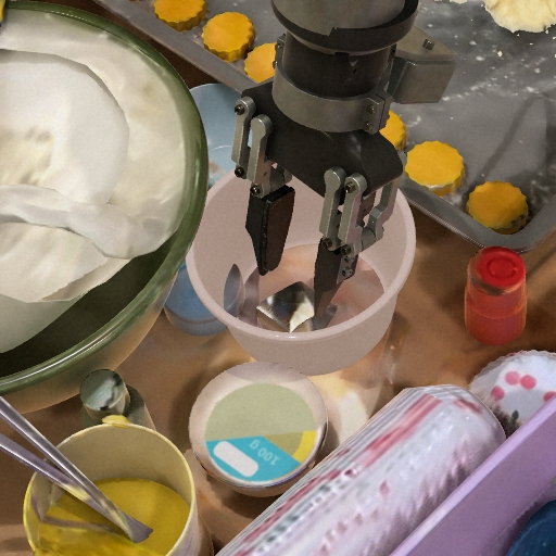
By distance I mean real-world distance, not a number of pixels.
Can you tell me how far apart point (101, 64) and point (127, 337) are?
0.168 m

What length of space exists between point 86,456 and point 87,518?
32mm

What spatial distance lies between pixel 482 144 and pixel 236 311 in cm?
19.3

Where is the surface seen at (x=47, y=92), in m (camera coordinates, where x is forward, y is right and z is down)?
(0.848, -0.138, -0.111)

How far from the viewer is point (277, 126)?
722mm

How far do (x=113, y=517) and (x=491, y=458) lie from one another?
7.65 inches

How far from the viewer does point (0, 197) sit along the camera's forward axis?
75.4cm

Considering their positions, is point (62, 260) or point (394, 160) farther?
point (62, 260)

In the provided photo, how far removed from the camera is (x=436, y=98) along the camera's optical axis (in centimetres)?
73.6

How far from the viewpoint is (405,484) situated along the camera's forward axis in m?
0.713

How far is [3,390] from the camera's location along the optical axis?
2.349 ft

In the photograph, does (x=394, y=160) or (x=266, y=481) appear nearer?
(x=394, y=160)

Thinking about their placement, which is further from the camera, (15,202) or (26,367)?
(26,367)

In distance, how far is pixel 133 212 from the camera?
30.31 inches

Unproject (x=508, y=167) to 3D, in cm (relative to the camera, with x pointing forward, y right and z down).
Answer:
(88.7, 14.4, -6.9)

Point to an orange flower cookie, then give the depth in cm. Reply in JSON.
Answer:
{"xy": [238, 29], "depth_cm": 96.1}

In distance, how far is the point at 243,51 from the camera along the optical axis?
0.959 m

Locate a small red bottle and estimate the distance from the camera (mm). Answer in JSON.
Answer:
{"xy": [488, 331], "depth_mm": 813}

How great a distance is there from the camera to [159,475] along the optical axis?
75.6cm
